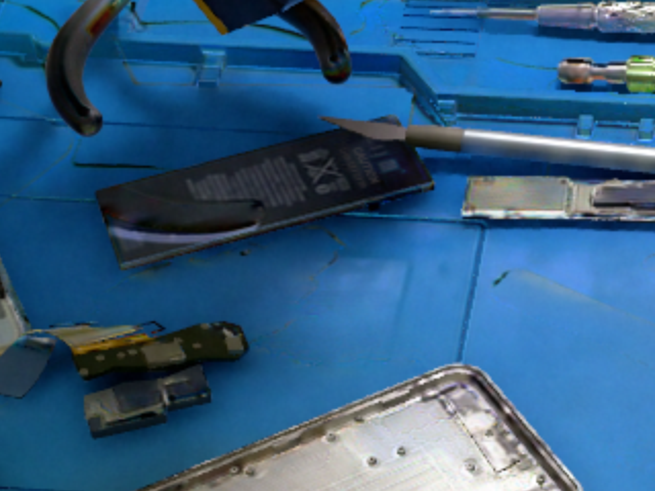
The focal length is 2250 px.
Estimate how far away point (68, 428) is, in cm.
60.1
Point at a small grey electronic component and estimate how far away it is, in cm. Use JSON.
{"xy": [121, 412], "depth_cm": 59.9}
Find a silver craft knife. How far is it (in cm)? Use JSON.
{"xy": [494, 148], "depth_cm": 68.0}
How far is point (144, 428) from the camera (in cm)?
60.1
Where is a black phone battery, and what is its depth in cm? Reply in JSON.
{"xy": [160, 224], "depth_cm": 65.9}
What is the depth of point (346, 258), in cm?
65.5
